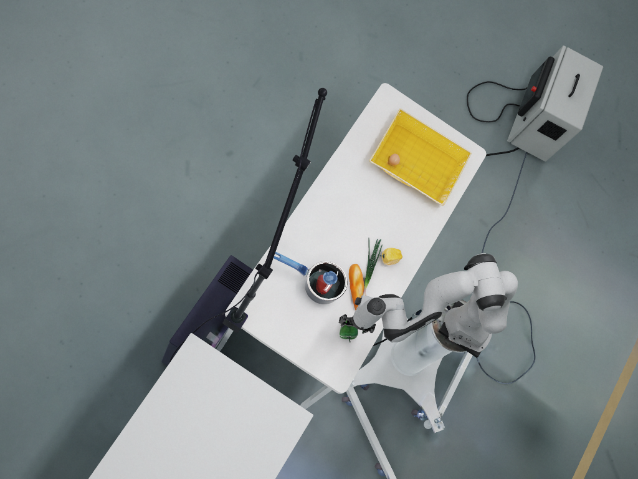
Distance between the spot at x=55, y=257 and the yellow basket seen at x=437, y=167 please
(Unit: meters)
1.88 m
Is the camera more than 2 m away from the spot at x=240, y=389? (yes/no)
Yes
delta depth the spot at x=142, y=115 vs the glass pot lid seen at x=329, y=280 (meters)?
1.00 m
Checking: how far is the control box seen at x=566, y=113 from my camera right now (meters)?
4.93 m
